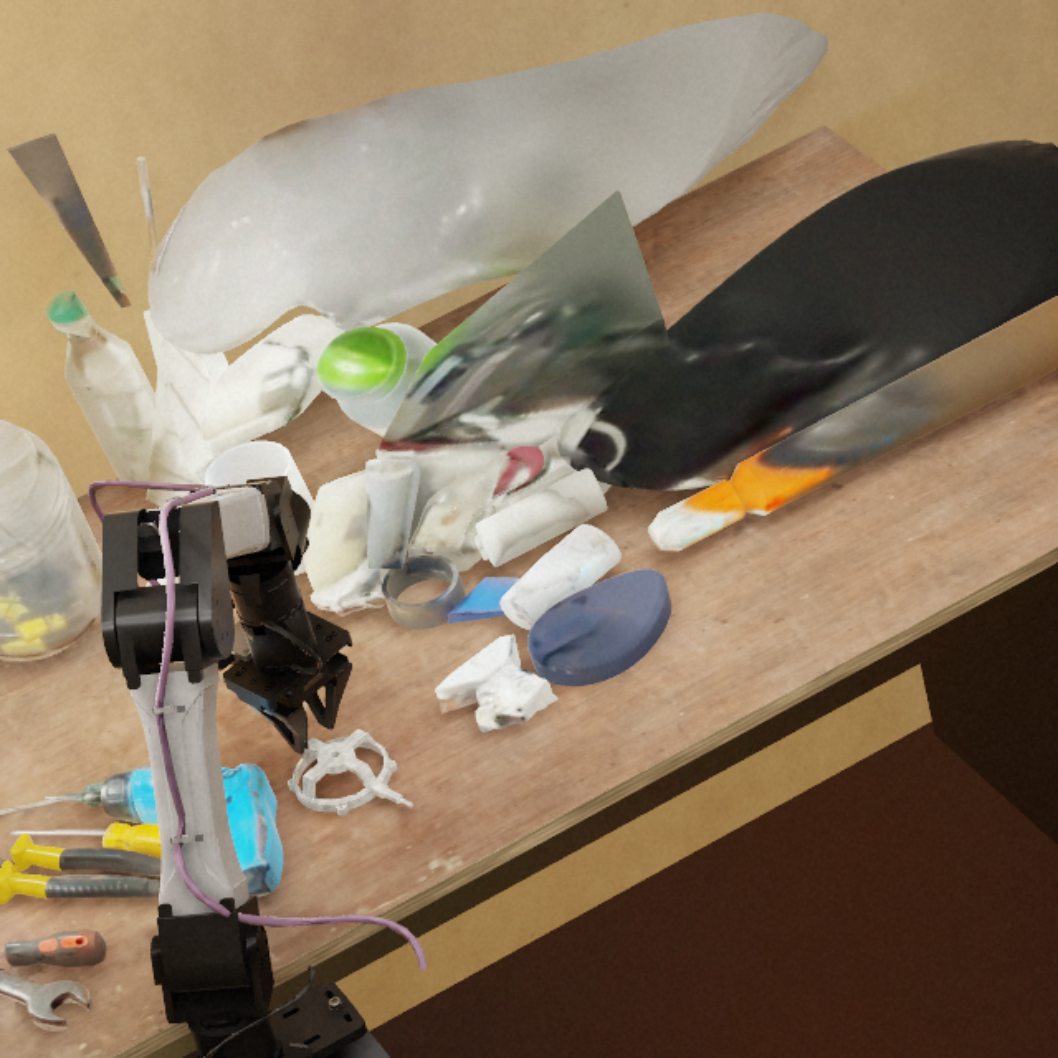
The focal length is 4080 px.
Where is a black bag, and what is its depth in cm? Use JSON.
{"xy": [718, 372], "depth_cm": 382.4}
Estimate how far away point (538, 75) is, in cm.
405.5
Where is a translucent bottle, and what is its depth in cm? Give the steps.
Pixel: (119, 399)
Edge pixels: (77, 401), (142, 367)
Size in pixels = sqrt((142 - 77)^2 + (401 - 367)^2) = 73 px
Physical size: about 7.0 cm
Depth = focal length * physical size / size in pixels = 4080 * 7.0 / 73 = 391.2 cm
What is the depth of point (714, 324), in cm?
385.9
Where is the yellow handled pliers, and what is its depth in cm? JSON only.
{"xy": [53, 885], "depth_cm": 354.9}
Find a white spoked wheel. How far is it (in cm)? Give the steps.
Pixel: (334, 752)
Edge pixels: (292, 777), (396, 767)
Size in pixels = sqrt((396 - 292)^2 + (777 - 767)^2) = 104 px
Physical size: about 9.3 cm
Depth = focal length * physical size / size in pixels = 4080 * 9.3 / 104 = 364.8 cm
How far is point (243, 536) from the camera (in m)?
3.37
